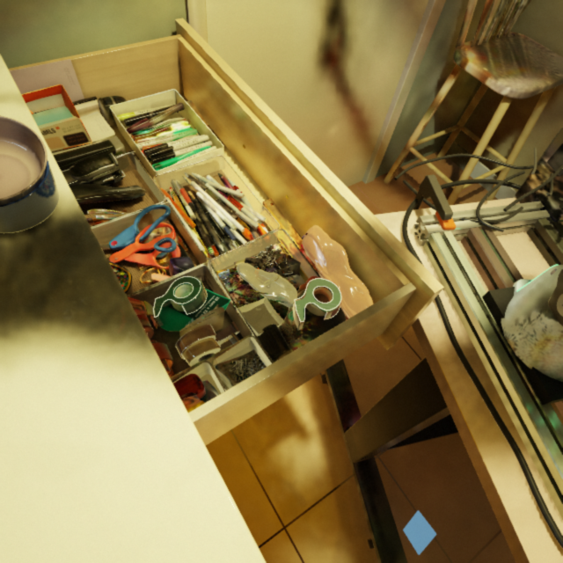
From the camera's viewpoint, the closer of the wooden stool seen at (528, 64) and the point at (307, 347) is the point at (307, 347).
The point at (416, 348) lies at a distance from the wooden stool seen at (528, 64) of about 1.097 m.
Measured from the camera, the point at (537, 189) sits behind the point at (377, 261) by 0.152 m.
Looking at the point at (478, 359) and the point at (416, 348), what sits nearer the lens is the point at (478, 359).
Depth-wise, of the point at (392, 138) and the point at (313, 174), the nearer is the point at (313, 174).
